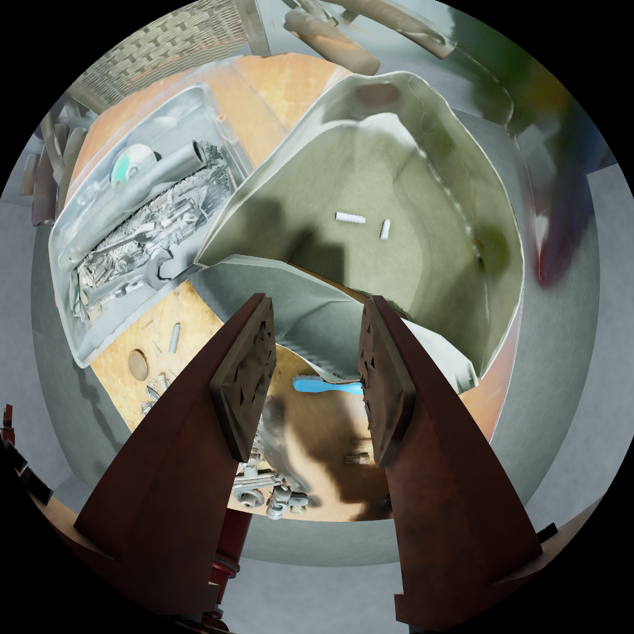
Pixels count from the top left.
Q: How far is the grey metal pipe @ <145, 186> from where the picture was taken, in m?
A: Its depth is about 0.200 meters.
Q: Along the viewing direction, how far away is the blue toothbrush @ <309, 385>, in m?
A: Depth: 0.257 meters.
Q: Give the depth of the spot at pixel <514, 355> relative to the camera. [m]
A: Looks like 0.267 meters.
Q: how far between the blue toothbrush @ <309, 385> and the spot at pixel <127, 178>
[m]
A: Around 0.381 meters.
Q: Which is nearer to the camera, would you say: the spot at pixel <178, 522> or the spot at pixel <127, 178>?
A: Going with the spot at pixel <178, 522>.
